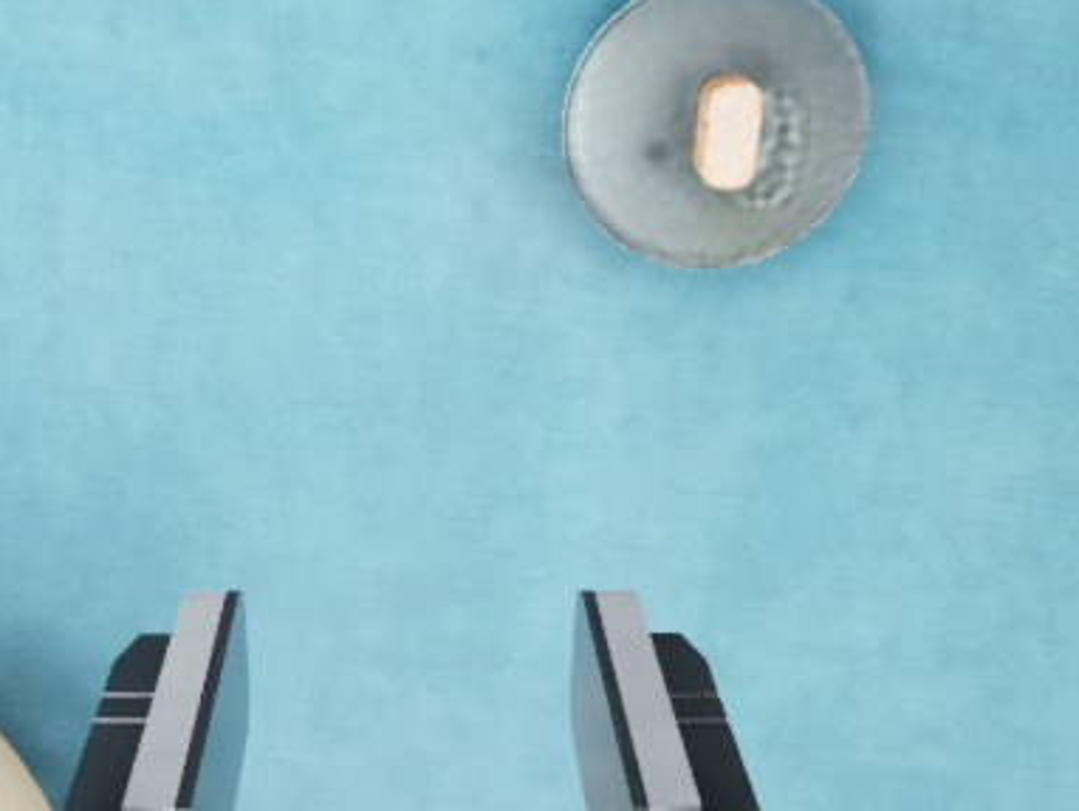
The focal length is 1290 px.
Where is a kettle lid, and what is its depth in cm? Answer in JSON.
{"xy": [741, 128], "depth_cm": 25.1}
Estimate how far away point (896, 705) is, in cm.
33.5
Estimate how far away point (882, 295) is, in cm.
29.1
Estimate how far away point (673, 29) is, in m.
0.253
